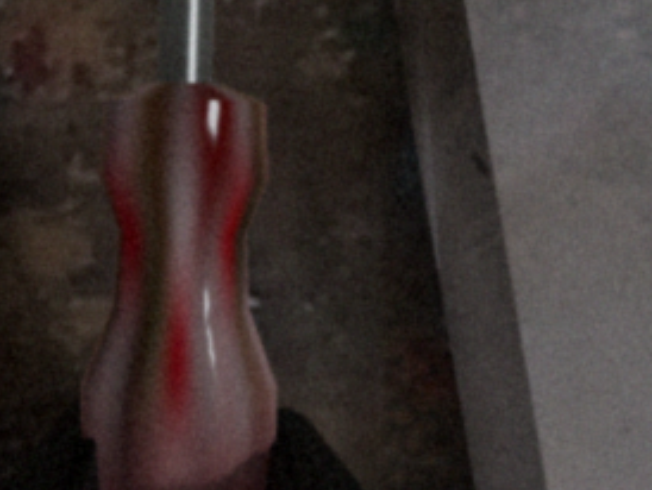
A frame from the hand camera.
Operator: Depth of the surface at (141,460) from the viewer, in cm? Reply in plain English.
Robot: The depth at the surface at (141,460) is 7.8 centimetres.
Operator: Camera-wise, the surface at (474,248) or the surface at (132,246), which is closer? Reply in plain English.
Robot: When the surface at (474,248) and the surface at (132,246) are compared by distance to the camera, the closer is the surface at (132,246).
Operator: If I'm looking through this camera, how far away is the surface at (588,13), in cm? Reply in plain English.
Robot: The depth of the surface at (588,13) is 11.2 centimetres.
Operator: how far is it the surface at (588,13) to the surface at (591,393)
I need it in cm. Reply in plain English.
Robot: The distance of the surface at (588,13) from the surface at (591,393) is about 5.0 centimetres.
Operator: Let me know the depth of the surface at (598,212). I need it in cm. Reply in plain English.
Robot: The camera's distance to the surface at (598,212) comes out to 11.5 centimetres.
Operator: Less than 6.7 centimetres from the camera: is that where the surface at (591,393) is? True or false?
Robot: false
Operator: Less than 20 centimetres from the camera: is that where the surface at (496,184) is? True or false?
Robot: true
